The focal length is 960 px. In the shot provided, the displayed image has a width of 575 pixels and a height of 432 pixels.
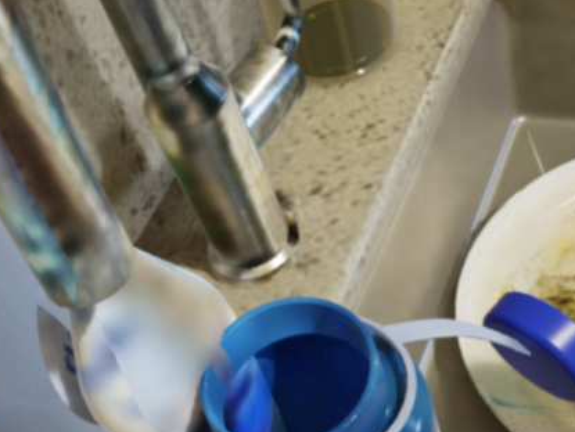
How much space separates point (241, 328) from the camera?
1.230ft

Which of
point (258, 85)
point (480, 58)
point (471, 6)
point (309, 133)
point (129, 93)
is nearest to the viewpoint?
point (258, 85)

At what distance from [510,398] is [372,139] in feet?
0.593

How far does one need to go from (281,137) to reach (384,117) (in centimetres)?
6.4

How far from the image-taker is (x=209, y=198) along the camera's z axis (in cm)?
48.3

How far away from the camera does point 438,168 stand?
2.101ft

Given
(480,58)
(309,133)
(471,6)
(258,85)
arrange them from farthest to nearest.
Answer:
(480,58) → (471,6) → (309,133) → (258,85)

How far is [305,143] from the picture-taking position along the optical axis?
0.595 m

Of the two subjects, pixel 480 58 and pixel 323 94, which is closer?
pixel 323 94

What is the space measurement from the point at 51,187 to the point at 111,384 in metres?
0.115

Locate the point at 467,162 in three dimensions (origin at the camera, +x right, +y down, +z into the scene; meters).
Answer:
(0.128, -0.038, 0.696)

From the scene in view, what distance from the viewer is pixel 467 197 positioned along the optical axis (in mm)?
707

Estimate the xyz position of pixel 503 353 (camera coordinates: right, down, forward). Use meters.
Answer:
(0.106, 0.068, 0.476)

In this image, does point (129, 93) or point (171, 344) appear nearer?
point (171, 344)

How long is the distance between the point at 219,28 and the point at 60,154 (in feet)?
1.307

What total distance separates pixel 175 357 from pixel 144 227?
243mm

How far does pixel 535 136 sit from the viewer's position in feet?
2.536

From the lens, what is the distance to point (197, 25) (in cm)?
60.7

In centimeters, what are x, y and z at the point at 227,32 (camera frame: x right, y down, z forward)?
(-4.0, -12.1, 64.1)

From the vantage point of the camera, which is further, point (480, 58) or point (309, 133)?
point (480, 58)

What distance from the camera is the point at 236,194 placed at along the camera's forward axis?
0.484m

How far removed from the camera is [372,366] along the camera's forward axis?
0.344 m

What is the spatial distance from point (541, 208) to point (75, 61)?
0.349m
